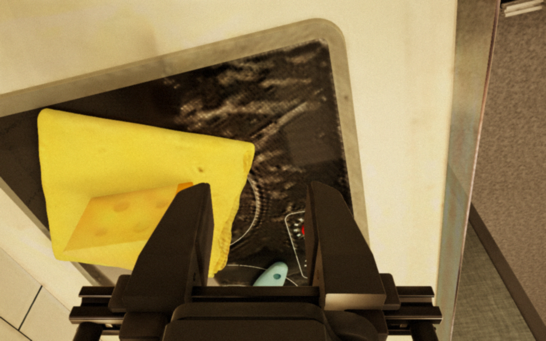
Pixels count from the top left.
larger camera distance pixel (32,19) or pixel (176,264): pixel (32,19)
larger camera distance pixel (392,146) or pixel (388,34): pixel (392,146)
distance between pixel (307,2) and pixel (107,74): 91 millimeters
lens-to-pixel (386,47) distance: 162 millimeters
